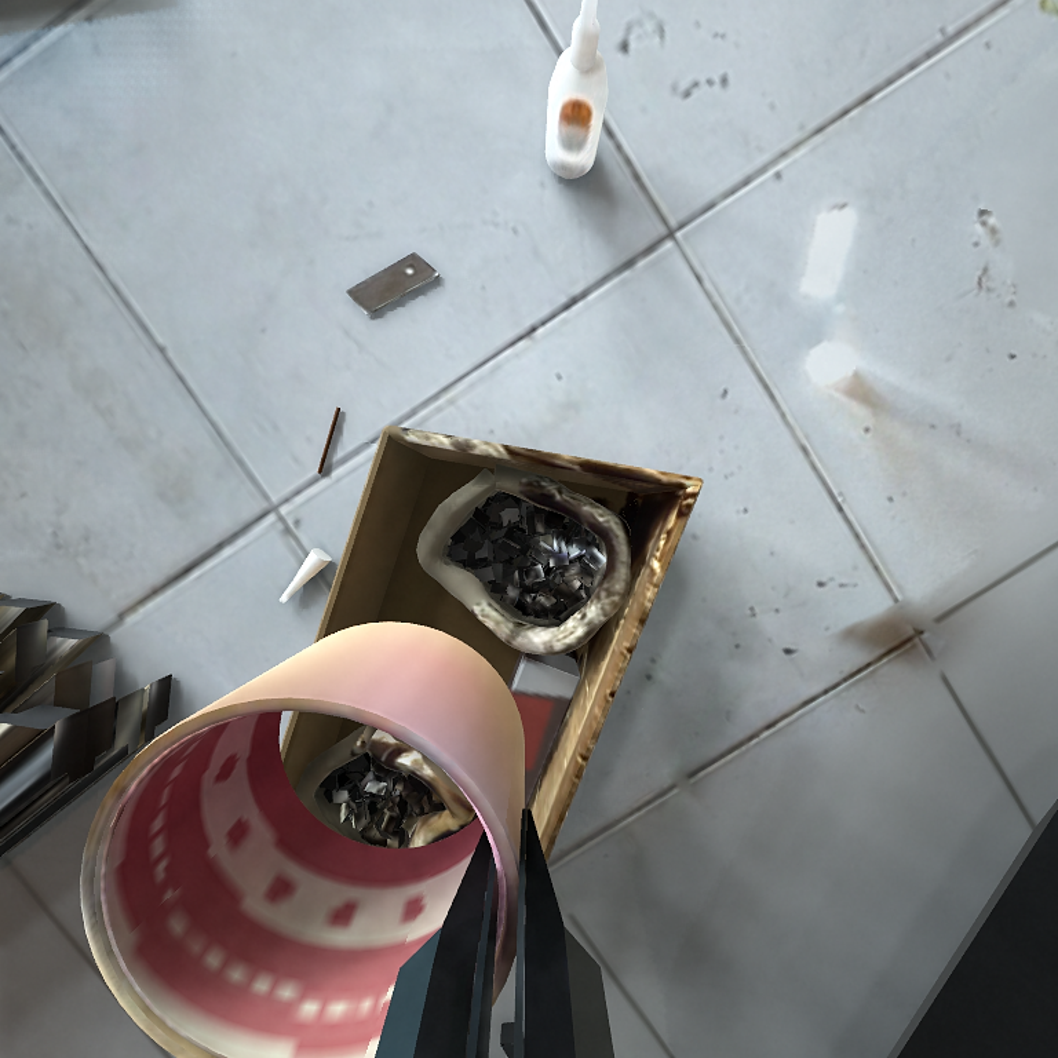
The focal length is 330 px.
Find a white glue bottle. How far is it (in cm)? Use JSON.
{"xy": [566, 150], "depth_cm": 18.4}
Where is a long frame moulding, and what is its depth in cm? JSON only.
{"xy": [18, 784], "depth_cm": 17.0}
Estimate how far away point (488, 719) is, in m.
0.08
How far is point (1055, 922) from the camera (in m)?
0.17
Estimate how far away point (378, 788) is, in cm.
19.2
